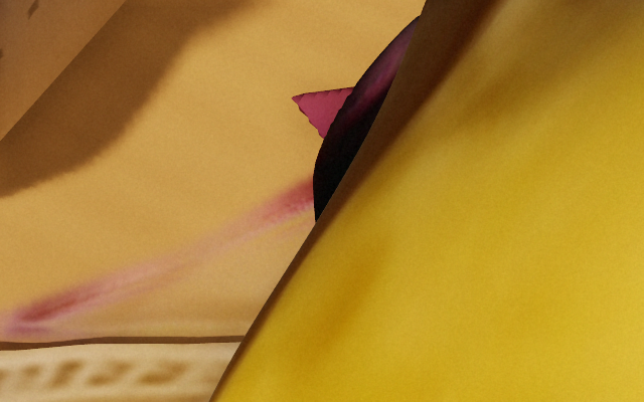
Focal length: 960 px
Input: Let me know the depth of pixel (373,203).
Output: 4.6 inches
Input: Give me the direct distance from pixel (373,203) to pixel (495,182).
Output: 0.8 inches
Input: Who is nearer to the camera, pixel (100,19) or pixel (326,363)?
Output: pixel (326,363)
Input: How far is pixel (380,78) from pixel (562,381)?
Output: 4.8 inches
